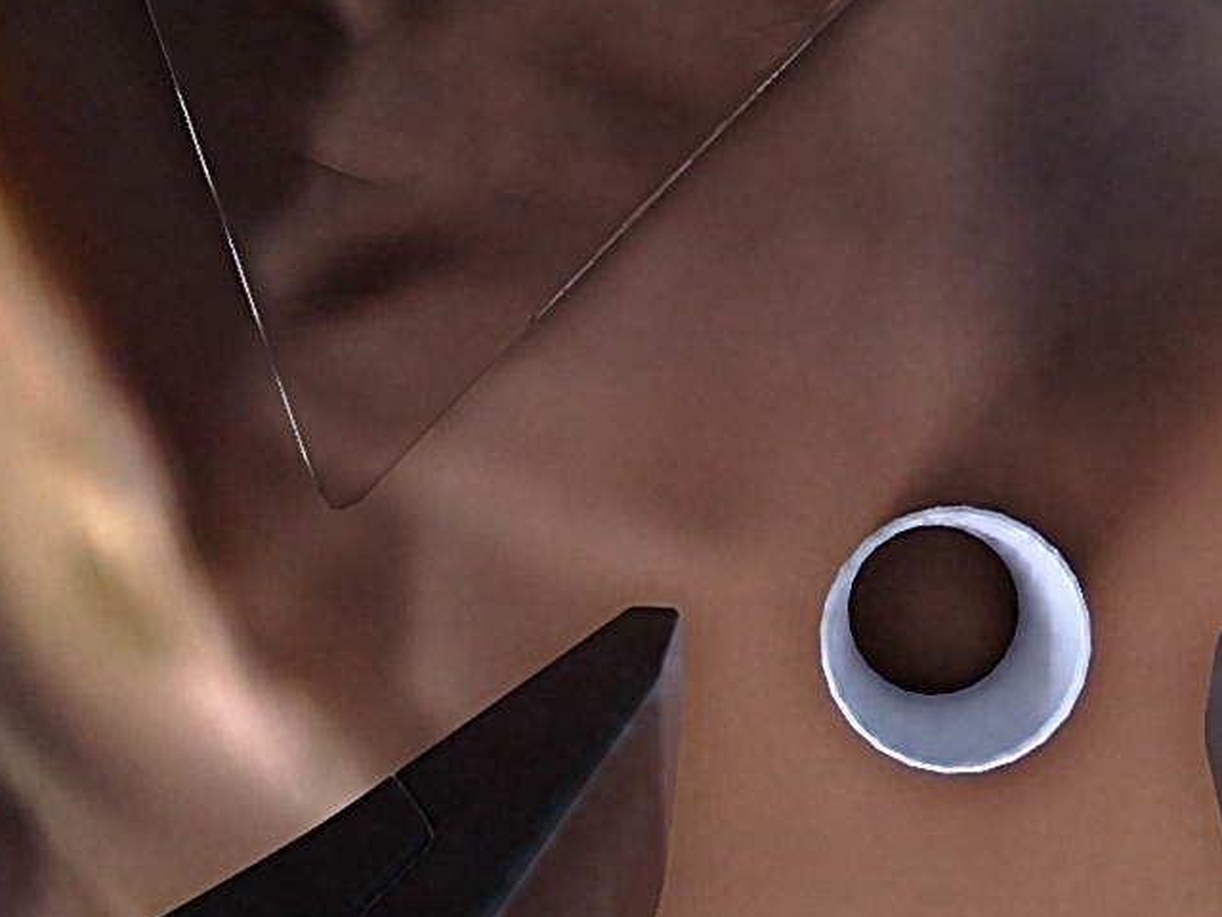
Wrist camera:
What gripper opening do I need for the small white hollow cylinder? 22 mm
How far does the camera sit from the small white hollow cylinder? 117 mm
